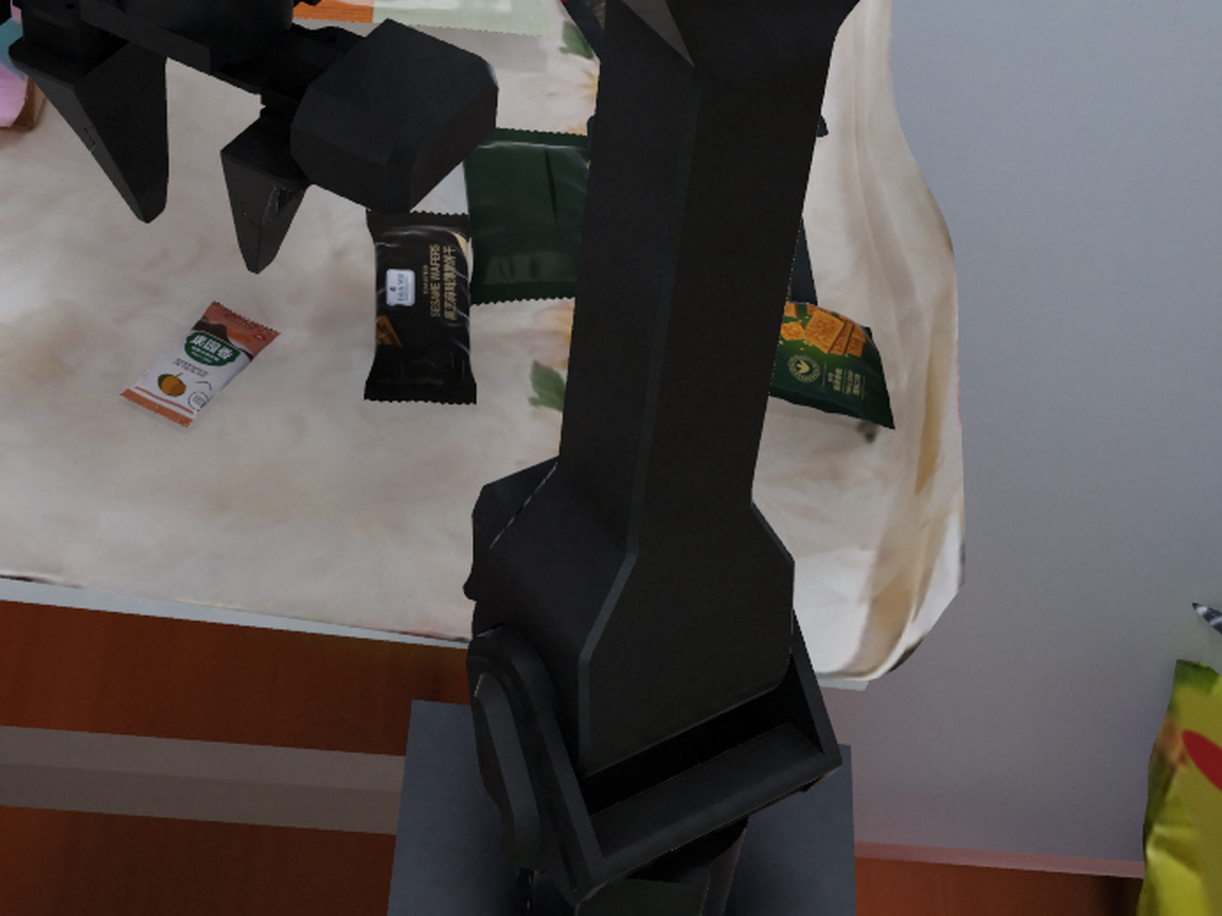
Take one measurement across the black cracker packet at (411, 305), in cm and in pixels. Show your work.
Real size ≈ 3.4 cm
Opposite edges: (374, 305), (469, 306)
Apparent size = √((469 - 374)² + (306 - 305)²) = 95 px
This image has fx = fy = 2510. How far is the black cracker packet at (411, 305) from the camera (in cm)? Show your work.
Depth = focal length × real size / apparent size = 2510 × 3.4 / 95 = 89.8 cm
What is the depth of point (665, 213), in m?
0.55
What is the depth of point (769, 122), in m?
0.54
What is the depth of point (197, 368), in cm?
86.4
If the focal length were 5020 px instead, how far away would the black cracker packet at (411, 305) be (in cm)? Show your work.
Depth = focal length × real size / apparent size = 5020 × 3.4 / 95 = 179.7 cm
